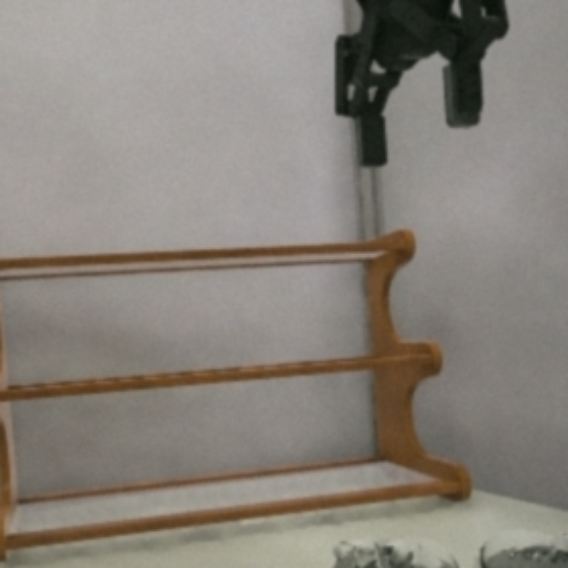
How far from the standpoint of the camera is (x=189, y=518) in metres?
0.610

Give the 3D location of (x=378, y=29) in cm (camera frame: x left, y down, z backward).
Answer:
(-6.2, -17.3, -50.0)

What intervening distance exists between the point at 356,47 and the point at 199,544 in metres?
0.449

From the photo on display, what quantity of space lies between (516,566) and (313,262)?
1.659 feet

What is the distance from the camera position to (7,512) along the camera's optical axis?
595mm

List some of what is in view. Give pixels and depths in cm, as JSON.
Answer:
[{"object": "brown wooden shoe shelf", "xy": [61, 524], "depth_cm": 61.6}]

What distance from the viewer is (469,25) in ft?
1.415

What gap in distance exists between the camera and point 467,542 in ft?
1.906

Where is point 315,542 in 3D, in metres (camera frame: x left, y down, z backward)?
(-0.029, 0.241, -0.594)

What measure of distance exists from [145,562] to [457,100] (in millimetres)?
438

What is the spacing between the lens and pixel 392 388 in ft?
2.773

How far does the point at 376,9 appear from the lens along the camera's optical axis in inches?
20.11

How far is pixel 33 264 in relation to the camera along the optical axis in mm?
664

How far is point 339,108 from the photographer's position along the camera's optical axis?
0.548 meters
